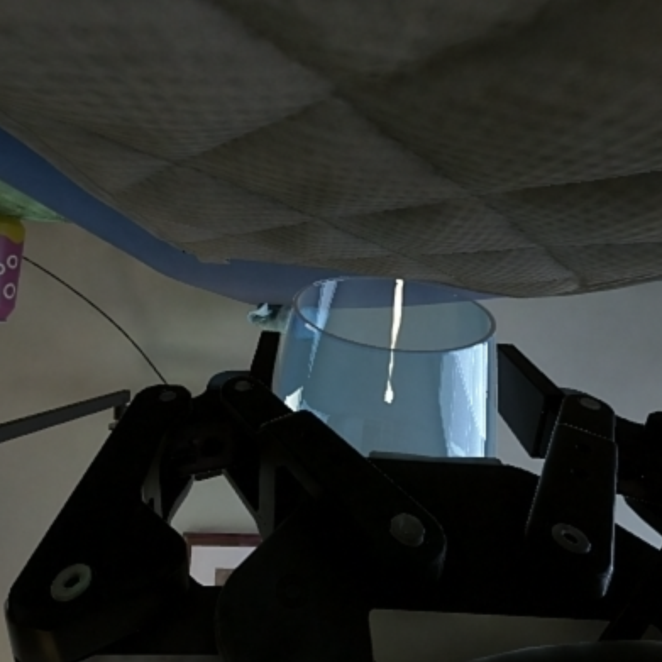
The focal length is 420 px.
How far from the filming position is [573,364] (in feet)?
3.745

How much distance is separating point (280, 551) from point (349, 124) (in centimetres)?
7.3

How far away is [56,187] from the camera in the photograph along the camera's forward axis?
14.7cm

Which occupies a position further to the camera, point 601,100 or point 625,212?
point 625,212

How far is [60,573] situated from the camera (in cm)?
6.4

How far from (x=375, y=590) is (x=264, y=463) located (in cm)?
3.6

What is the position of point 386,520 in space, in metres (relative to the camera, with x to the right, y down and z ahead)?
(0.008, 0.029, 0.073)

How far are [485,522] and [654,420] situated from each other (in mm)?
64

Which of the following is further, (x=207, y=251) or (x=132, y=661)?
(x=207, y=251)

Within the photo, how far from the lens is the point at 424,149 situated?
0.076 meters

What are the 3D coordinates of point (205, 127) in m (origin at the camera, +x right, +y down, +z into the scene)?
(-0.023, -0.038, 0.069)

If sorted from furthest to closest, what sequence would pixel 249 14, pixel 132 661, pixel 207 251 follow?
pixel 207 251 → pixel 132 661 → pixel 249 14

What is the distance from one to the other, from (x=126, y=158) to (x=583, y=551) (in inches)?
4.60

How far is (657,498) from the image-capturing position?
0.118 meters

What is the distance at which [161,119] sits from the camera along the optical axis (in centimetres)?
6.4

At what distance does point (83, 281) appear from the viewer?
0.948m

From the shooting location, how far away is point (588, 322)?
1.145 metres

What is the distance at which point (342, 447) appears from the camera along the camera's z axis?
88mm

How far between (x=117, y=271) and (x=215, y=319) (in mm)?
263

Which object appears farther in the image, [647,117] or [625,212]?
[625,212]

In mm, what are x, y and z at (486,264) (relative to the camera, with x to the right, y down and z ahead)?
(59, -28, 163)

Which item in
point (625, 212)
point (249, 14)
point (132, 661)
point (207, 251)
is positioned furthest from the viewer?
point (207, 251)

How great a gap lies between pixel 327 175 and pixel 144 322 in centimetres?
99.3
